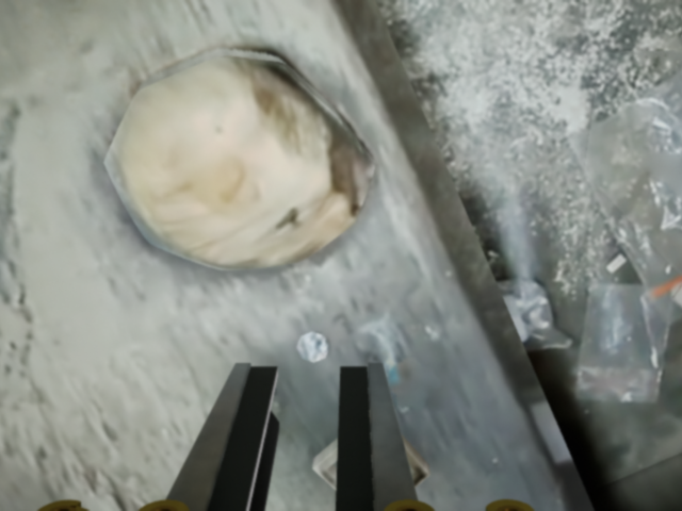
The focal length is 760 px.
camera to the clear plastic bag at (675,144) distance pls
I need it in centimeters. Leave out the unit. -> 32.0
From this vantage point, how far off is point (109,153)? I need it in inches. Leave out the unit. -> 8.1
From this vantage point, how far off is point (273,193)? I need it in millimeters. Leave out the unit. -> 190
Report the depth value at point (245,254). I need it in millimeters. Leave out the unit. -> 207
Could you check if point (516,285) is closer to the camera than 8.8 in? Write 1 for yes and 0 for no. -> 0
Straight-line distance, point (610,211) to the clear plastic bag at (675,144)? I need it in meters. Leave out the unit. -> 0.038
